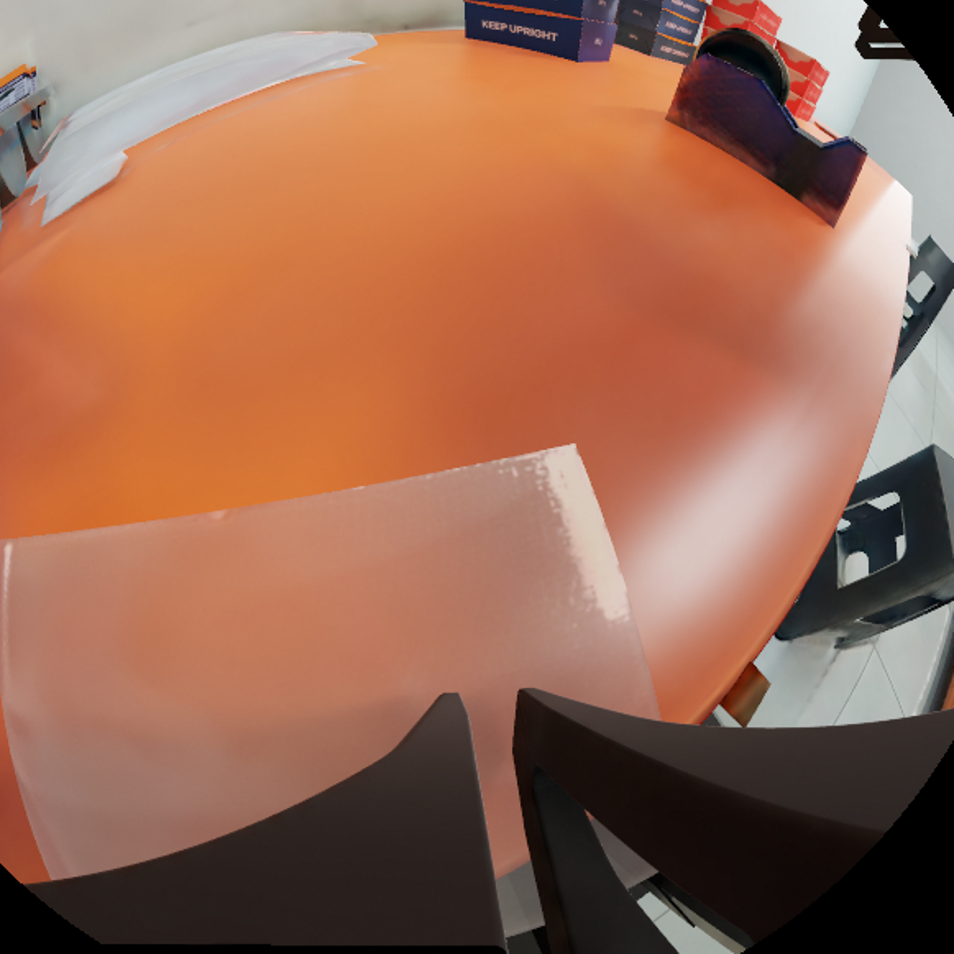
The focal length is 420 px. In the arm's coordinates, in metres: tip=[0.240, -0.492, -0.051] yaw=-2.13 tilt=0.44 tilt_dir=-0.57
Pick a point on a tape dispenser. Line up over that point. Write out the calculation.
Tape dispenser: pixel (711, 94)
Going straight down, the gripper lands at: (483, 718)
Gap right in the picture ≈ 0.203 m
Gap up in the picture ≈ 0.329 m
Picture right, in the arm's axes = (cos(yaw), sin(yaw)) = (cos(-2.13), sin(-2.13)) = (-0.531, -0.848)
Picture up, in the arm's axes = (-sin(yaw), cos(yaw)) = (0.848, -0.531)
Move = gap right * picture right + gap up * picture up = 0.203 * (-0.531, -0.848) + 0.329 * (0.848, -0.531) = (0.171, -0.347) m
Goal = tip + move = (0.240, -0.492) + (0.171, -0.347) = (0.411, -0.839) m
Length of the move = sqrt(0.171^2 + (-0.347)^2) = 0.387 m
Already lined up (within 0.02 m)? 0.387 >= 0.02, so no
